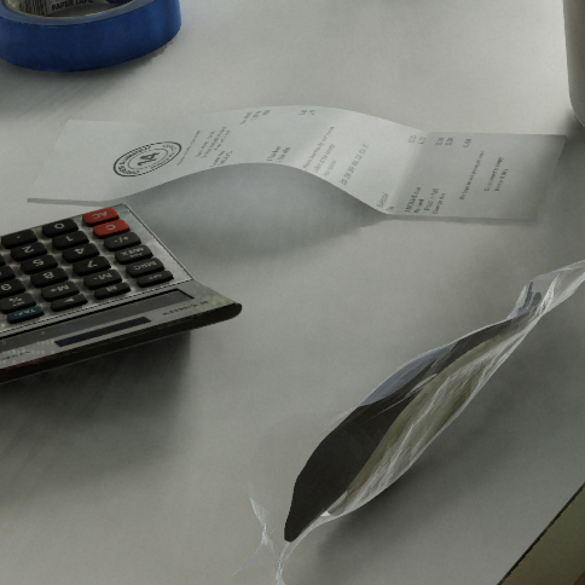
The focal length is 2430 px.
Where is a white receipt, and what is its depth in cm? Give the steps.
Pixel: (128, 150)
Opposite edges: (54, 146), (554, 169)
Size in pixels = √((554 − 54)² + (169 − 146)²) = 501 px
Actual size ≈ 22.7 cm
Distance from the camera = focal length × actual size / size in pixels = 2430 × 22.7 / 501 = 110.1 cm
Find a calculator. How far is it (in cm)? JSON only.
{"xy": [102, 310], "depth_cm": 92.9}
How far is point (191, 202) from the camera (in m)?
1.039
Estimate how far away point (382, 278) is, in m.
0.959
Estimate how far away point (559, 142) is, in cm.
104.2
